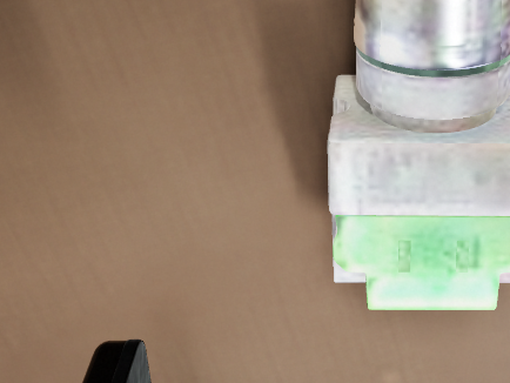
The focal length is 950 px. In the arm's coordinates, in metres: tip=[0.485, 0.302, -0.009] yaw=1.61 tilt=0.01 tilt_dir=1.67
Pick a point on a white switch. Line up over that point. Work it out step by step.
White switch: at (428, 45)
Where the gripper would land: (416, 254)
Error right in the picture ≈ 0.002 m
Error up in the picture ≈ 0.040 m
Picture right, in the arm's axes = (cos(yaw), sin(yaw)) = (cos(1.61), sin(1.61)) = (-0.039, 0.999)
Picture up, in the arm's axes = (-sin(yaw), cos(yaw)) = (-0.999, -0.039)
Move = error right × picture right + error up × picture up = 0.002 × (-0.039, 0.999) + 0.040 × (-0.999, -0.039) = (-0.040, 0.000) m
Target = tip + move = (0.485, 0.302) + (-0.040, 0.000) = (0.445, 0.302) m
Distance to move = √((-0.040)² + 0.000²) = 0.040 m
Lined up before the move (within 0.02 m)? 0.040 ≥ 0.02, so no
